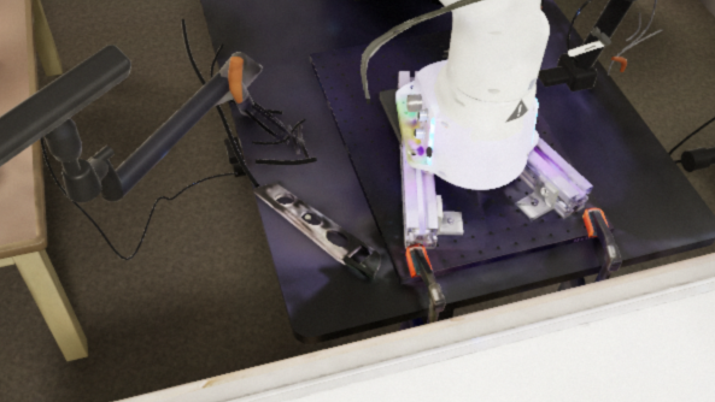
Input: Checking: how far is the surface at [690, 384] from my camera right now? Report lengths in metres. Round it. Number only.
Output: 0.9
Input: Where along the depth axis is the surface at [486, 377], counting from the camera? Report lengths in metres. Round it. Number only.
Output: 0.9
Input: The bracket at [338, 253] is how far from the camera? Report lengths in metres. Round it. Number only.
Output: 1.0
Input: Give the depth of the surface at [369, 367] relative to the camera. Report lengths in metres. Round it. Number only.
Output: 0.9
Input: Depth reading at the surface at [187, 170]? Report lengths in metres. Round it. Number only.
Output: 2.1
